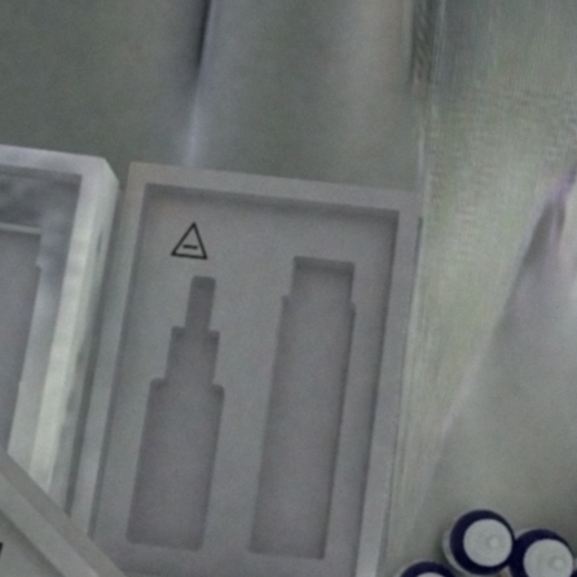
Query: What's the range from the camera to pixel (x=113, y=346)?
[A] 40.2in [B] 23.6in [C] 8.1in [D] 13.8in
Result: B
Query: Which object lies further away from the lens, pixel (x=183, y=443) or pixel (x=16, y=494)?
[A] pixel (x=16, y=494) [B] pixel (x=183, y=443)
Result: B
Query: Give the depth of pixel (x=142, y=454) relative to the camera.
[A] 24.4in [B] 14.3in [C] 8.4in [D] 41.4in
Result: A
Query: How do pixel (x=180, y=383) and pixel (x=7, y=463) compare, which is closer to the camera?
[A] pixel (x=180, y=383) [B] pixel (x=7, y=463)
Result: B
Query: depth from camera for pixel (x=180, y=490)
[A] 47.3in [B] 12.7in [C] 6.6in [D] 24.5in
Result: D
Query: From pixel (x=183, y=443), how far is pixel (x=180, y=383)?
[A] 2.1in [B] 0.5in [C] 1.1in [D] 4.2in
Result: C
